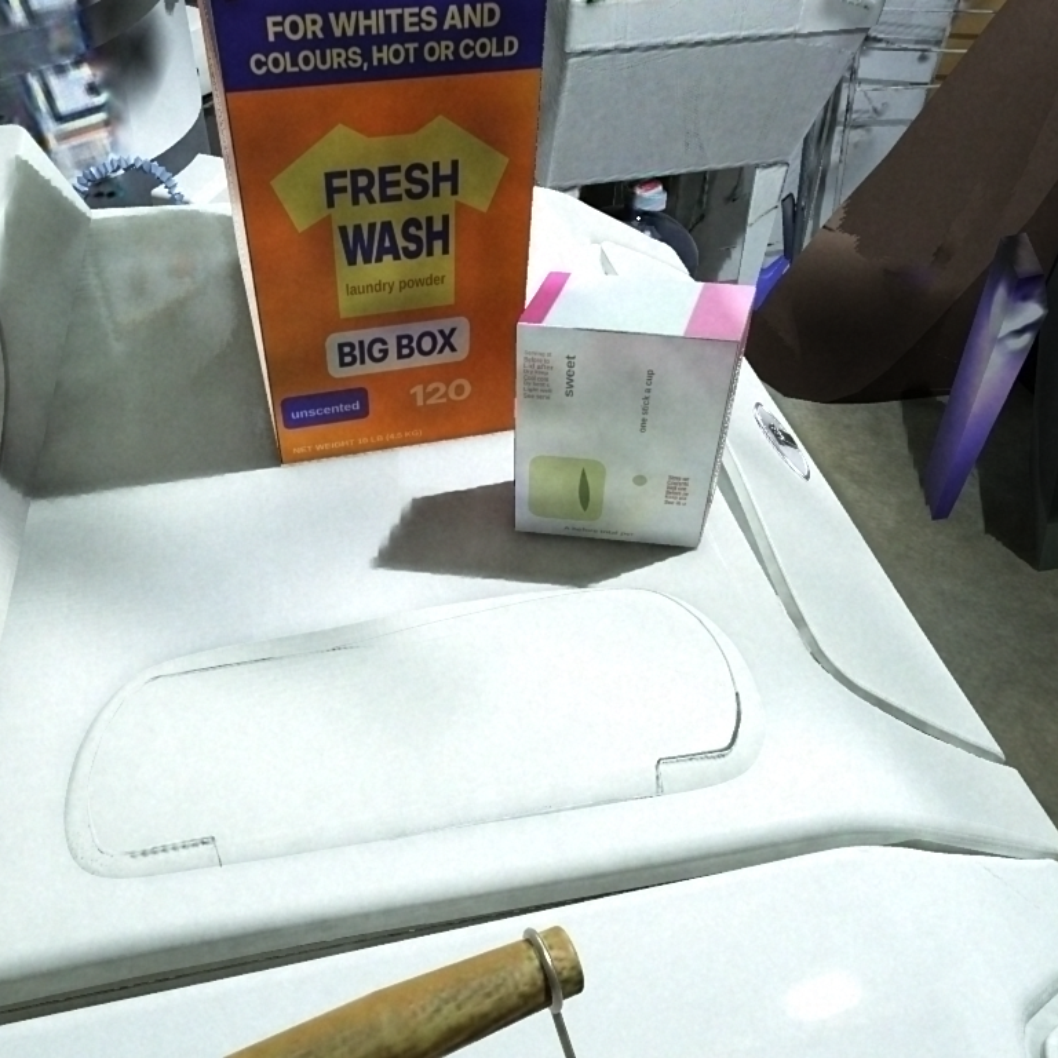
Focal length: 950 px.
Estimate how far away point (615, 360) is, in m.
0.47
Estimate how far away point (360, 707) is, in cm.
46.5
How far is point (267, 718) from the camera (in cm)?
46.0
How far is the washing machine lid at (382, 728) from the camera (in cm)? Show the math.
Actual span: about 33.2 cm
Endpoints: (68, 780), (747, 668)
Span in pixels = sqrt((747 - 68)^2 + (780 - 668)^2) = 688 px
Distance from the camera = focal length * actual span / span in pixels = 950 * 33.2 / 688 = 45.8 cm
